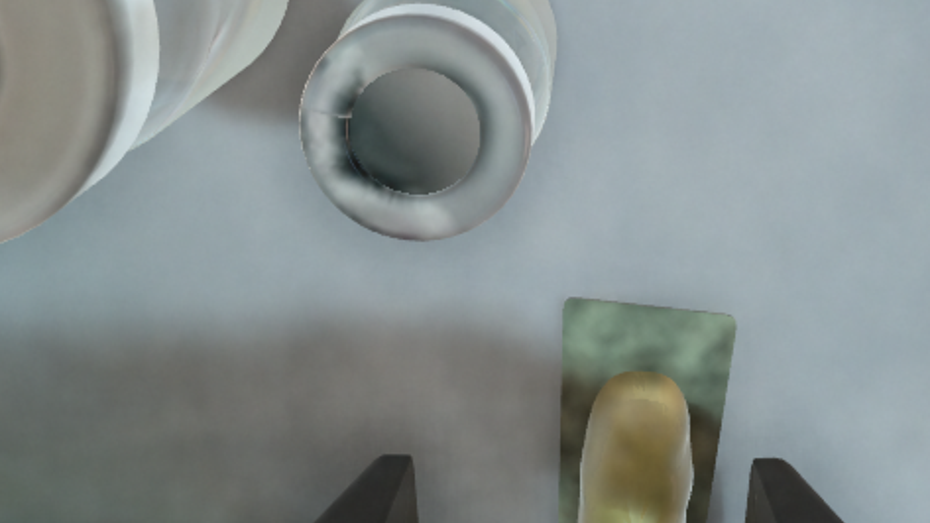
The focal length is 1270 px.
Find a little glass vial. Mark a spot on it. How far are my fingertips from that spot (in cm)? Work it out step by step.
Where the fingertips would meet: pixel (582, 507), depth: about 11.7 cm
Little glass vial: pixel (465, 109), depth: about 7.8 cm
Forward = object depth - fingertip depth = 7.8 - 11.7 = -3.9 cm
Right of the fingertips: about -0.6 cm
Down from the fingertips: about -3.2 cm
Distance = sqrt(forward^2 + right^2 + down^2) = sqrt((-3.9)^2 + (-0.6)^2 + (-3.2)^2) = 5.1 cm
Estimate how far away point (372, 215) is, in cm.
8.0
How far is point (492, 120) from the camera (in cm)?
7.8
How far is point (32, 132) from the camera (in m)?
0.068
